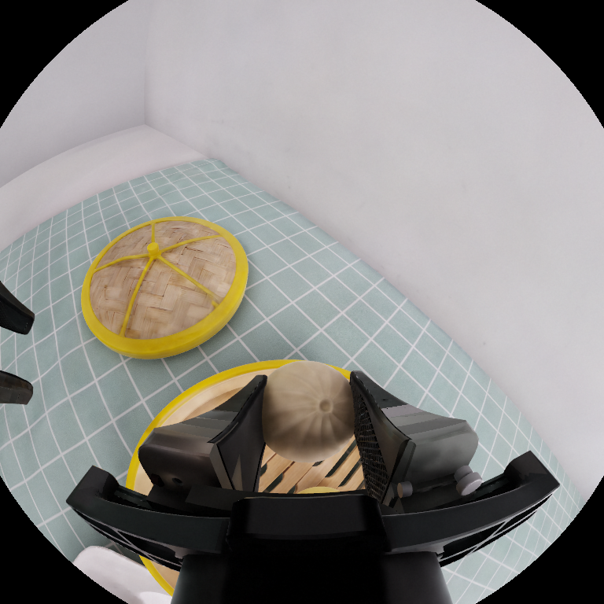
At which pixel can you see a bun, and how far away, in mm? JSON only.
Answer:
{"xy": [324, 428], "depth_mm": 87}

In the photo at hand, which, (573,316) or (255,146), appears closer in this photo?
(573,316)

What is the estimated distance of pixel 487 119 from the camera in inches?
5.59

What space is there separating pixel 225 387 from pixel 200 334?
0.229 ft

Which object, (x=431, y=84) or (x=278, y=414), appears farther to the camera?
(x=431, y=84)

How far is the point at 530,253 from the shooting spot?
0.581ft

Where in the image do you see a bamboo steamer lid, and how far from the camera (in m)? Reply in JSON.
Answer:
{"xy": [169, 303], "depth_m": 0.216}

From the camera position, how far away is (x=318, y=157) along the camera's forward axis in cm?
32.0

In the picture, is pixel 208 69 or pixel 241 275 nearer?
pixel 241 275

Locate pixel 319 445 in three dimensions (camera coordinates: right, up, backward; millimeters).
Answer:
(7, -59, -86)

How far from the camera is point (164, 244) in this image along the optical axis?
0.25 meters

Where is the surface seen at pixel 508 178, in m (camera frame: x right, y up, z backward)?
(0.216, 0.129, -0.161)

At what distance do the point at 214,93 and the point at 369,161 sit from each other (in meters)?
0.43

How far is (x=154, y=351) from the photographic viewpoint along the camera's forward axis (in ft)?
0.63

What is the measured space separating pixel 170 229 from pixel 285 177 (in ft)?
0.73

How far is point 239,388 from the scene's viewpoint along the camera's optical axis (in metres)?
0.18

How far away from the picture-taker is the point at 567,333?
0.535 feet

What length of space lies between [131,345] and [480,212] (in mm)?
391

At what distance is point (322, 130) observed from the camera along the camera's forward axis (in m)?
0.29
